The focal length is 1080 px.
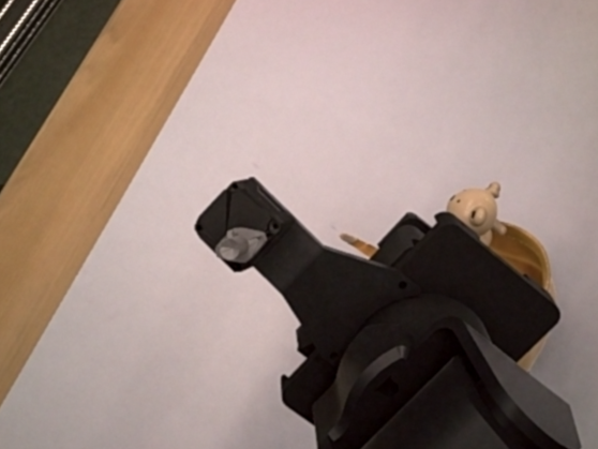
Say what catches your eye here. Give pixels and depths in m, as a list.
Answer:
- makeup brush (359,245): 0.538 m

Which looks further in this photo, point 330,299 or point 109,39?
point 109,39

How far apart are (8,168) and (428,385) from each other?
135.4 centimetres

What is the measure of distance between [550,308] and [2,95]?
4.576 ft

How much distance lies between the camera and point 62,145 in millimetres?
774

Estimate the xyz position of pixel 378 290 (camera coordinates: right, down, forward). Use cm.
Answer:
(3.1, 2.6, 41.5)

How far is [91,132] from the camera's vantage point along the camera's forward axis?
775mm

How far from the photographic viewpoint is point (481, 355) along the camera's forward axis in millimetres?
348

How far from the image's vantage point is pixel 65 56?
169.6 centimetres

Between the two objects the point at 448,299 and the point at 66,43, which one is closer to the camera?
the point at 448,299

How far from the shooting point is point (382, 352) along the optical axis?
0.378 m

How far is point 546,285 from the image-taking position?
21.70 inches

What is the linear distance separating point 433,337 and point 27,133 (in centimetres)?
135.8

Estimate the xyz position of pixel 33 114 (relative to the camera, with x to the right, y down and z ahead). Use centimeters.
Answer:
(-40.6, -16.9, 165.2)

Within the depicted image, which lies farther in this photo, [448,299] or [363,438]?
[448,299]

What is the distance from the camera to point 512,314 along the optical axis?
42.6 cm

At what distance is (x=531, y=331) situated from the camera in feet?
1.408

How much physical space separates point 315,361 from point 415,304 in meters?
0.048
